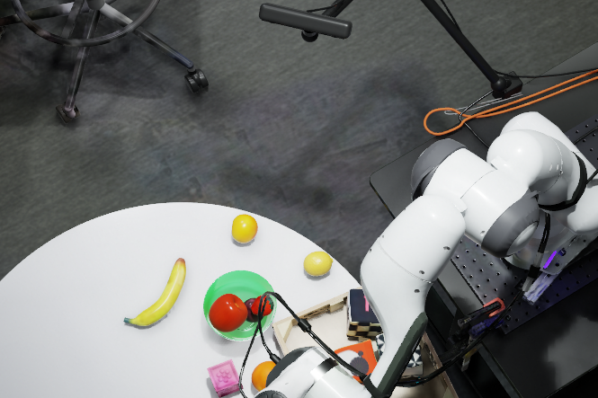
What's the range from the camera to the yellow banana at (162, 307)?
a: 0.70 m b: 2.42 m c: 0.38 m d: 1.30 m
b
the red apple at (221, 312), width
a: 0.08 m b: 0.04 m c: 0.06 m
a
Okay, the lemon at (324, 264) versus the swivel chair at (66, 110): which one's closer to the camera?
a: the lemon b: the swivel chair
a
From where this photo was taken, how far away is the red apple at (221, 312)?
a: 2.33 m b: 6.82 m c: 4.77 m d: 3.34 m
a
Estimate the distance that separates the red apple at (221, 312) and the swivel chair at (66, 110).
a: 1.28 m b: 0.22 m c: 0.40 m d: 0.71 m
a
